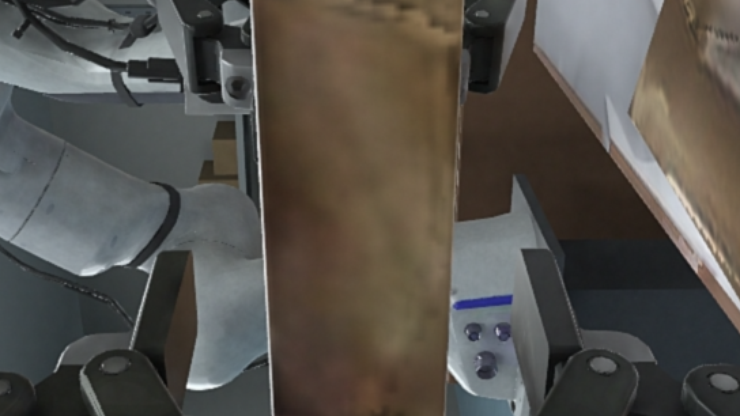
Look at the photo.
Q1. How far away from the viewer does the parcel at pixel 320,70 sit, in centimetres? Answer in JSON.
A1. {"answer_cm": 20.2}

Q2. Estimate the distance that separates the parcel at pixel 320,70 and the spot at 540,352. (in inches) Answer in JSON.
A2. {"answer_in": 3.0}

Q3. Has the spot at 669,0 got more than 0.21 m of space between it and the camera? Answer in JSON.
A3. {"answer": true}

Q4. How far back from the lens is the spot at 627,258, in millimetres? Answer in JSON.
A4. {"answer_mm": 1005}

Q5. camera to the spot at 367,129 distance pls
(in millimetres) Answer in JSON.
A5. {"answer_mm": 209}

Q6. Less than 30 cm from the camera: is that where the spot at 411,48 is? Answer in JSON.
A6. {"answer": true}

